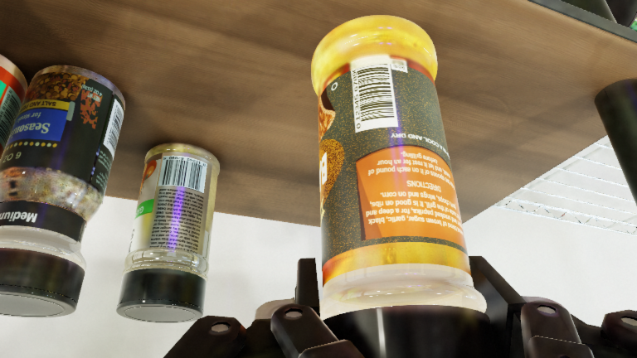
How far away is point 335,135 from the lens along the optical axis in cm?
16.3

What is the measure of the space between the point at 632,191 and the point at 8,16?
13.83 inches

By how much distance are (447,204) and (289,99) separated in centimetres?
16.6

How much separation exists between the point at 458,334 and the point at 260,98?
0.206 metres

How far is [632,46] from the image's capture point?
0.255 meters

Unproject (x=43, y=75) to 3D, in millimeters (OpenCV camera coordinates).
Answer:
(-153, -58, 252)

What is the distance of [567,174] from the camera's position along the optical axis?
33.49 inches

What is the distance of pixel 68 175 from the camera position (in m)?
0.228

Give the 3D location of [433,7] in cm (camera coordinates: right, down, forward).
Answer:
(5.8, -8.7, 22.9)

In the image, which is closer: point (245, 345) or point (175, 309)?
point (245, 345)

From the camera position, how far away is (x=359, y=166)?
0.150 m

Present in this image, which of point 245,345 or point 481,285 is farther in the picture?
point 481,285

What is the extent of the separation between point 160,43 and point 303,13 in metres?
0.081

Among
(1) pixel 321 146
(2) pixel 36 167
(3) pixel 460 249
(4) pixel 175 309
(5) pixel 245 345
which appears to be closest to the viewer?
(5) pixel 245 345

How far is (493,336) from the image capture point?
0.136 meters

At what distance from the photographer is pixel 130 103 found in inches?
11.39

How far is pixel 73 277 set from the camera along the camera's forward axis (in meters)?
0.217
